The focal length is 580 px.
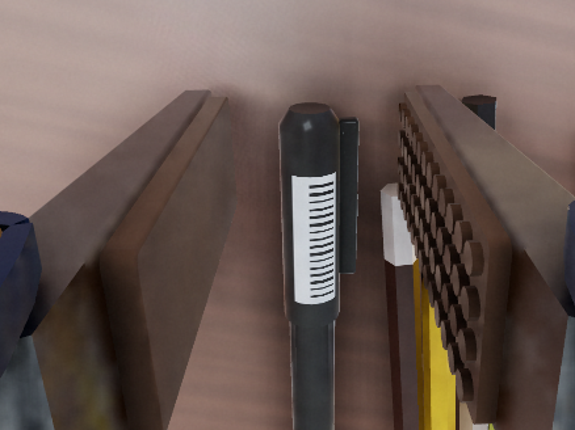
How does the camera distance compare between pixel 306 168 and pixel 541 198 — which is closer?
pixel 541 198

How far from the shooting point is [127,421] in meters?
0.06

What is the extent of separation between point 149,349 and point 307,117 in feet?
0.20

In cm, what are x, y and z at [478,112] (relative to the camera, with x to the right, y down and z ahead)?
(3.6, -2.0, 10.7)

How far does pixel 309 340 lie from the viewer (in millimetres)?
128

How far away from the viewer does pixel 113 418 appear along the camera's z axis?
0.05 meters

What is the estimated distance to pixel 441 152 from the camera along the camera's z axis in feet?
0.22

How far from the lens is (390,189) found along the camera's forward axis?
0.391 ft

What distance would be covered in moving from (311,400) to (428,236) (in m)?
0.07

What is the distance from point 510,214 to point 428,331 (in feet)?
0.28

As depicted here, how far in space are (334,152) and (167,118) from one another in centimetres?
3.7

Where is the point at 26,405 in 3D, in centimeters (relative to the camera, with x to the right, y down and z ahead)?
(-1.7, 1.2, 4.2)

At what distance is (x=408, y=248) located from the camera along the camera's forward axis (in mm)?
121

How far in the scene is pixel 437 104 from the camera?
8.4 cm

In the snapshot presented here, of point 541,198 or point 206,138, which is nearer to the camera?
point 541,198

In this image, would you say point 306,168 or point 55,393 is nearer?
point 55,393

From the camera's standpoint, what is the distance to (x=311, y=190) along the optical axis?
0.365ft

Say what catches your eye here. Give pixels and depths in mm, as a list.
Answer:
- black pen (317, 370): 132 mm
- dark brown coloured pencil (407, 353): 133 mm
